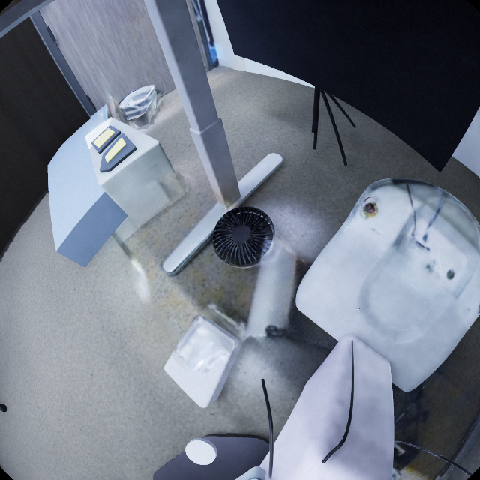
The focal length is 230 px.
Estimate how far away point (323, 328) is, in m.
0.631
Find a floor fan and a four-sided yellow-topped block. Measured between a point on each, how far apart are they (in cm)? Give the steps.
Floor fan: at (242, 238), depth ≈ 71.3 cm
Four-sided yellow-topped block: at (100, 142), depth ≈ 73.3 cm
Offset in the image plane ≈ 68.4 cm
Depth offset = 73.3 - 71.3 = 2.0 cm
Straight-line distance = sqrt(offset in the image plane^2 + depth offset^2) = sqrt(68.4^2 + 2.0^2) = 68.4 cm
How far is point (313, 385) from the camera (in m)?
0.491
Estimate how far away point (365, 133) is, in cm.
97.4
